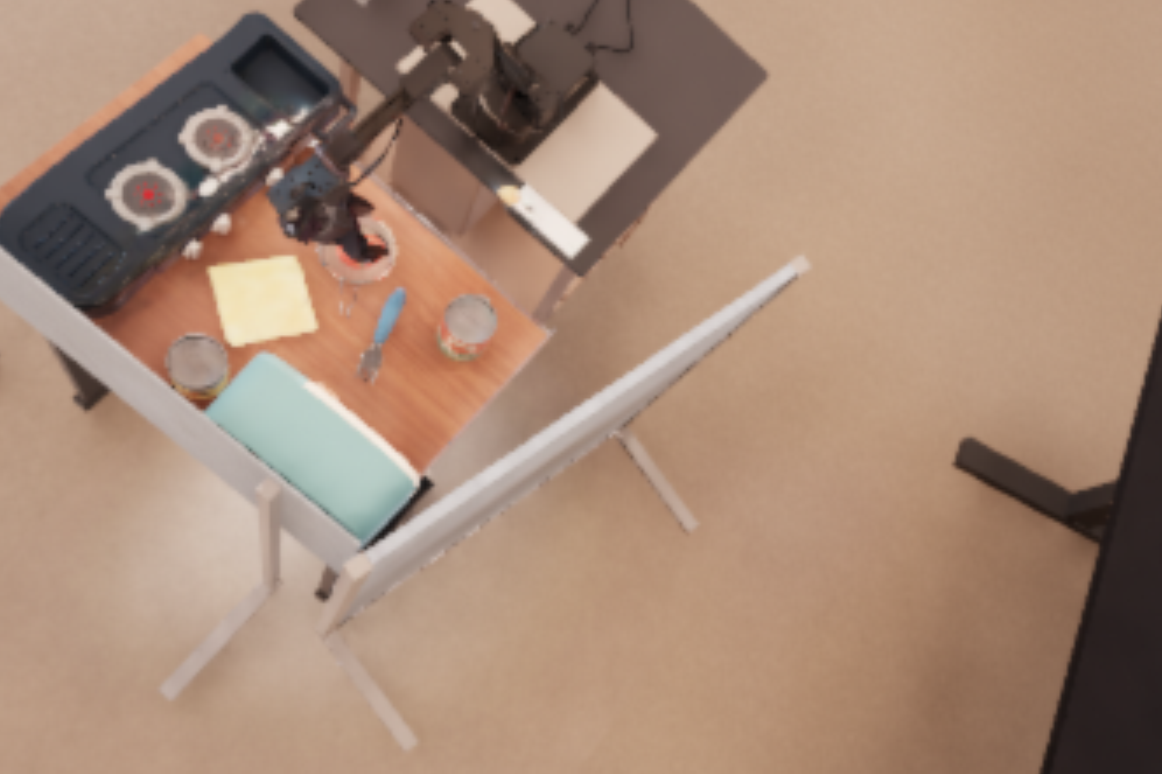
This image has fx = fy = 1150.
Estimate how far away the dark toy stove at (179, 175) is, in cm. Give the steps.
Actual span: about 18.4 cm
Edges: (126, 111), (227, 232)
Span in the image = sqrt((227 - 126)^2 + (232 - 111)^2) = 158 px
Depth = focal length * actual span / span in the image = 1150 * 18.4 / 158 = 133.9 cm
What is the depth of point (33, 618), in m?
1.91
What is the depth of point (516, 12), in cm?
167.3
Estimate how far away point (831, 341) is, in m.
2.58
